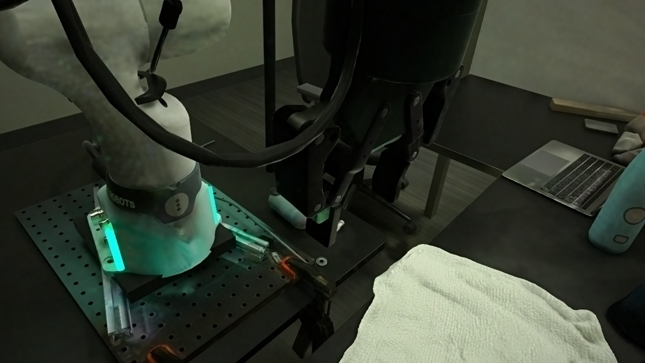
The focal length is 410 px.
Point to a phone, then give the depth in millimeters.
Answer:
[613,131], 1216 millimeters

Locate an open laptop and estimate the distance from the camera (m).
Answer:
(564, 183), 0.961 m

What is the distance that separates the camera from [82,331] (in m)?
0.556

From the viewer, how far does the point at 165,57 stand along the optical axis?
1.545 ft

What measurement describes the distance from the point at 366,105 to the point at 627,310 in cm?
65.5

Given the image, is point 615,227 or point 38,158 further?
point 38,158

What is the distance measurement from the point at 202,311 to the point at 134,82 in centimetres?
32.2

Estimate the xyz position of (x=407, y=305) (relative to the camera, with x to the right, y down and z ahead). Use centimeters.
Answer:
(13.0, 18.9, 63.0)

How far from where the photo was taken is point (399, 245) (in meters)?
1.850

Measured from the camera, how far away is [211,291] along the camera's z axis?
2.009ft

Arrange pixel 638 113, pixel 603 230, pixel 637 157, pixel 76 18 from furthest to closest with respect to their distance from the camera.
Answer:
pixel 638 113, pixel 603 230, pixel 637 157, pixel 76 18

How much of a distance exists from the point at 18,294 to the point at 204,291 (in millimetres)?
266

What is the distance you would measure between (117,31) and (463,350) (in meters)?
0.578

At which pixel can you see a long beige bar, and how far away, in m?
(626, 116), 1.300 m

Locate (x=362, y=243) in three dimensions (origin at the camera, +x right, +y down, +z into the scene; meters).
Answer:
(0.070, 0.110, 0.734)

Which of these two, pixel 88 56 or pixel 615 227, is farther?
pixel 615 227

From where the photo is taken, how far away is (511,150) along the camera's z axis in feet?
3.612

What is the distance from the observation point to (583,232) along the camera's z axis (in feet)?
2.716

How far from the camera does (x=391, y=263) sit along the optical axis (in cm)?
174.9

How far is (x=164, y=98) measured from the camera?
50.3 centimetres
